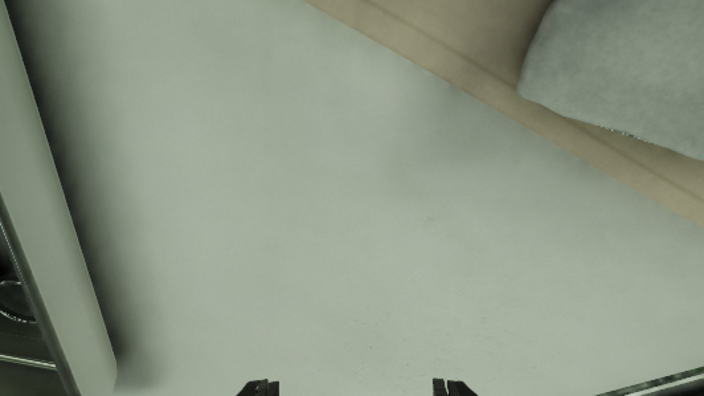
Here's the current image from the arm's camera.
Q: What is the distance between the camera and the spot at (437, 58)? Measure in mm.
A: It's roughly 179 mm from the lens.
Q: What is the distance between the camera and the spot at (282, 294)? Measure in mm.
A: It's roughly 257 mm from the lens.
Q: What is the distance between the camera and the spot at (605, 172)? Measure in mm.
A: It's roughly 193 mm from the lens.
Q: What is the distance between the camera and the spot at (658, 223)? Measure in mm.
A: It's roughly 206 mm from the lens.
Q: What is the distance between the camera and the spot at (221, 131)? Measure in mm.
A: It's roughly 210 mm from the lens.
